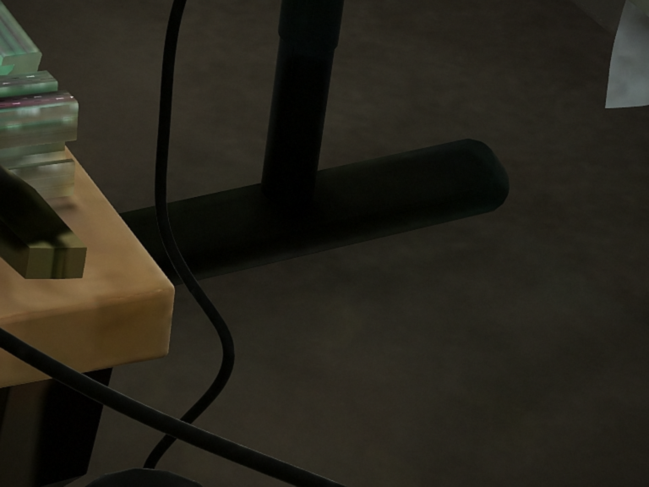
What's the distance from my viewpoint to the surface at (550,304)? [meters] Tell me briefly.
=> The depth is 2.15 m.
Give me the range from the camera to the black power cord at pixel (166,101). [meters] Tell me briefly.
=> Maybe 1.25 m.
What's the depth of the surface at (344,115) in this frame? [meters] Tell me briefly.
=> Maybe 2.37 m.
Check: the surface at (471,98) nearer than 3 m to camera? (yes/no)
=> yes
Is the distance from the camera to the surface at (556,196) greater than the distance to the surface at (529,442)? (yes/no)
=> yes
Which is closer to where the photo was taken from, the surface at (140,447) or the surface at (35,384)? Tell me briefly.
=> Should be the surface at (35,384).
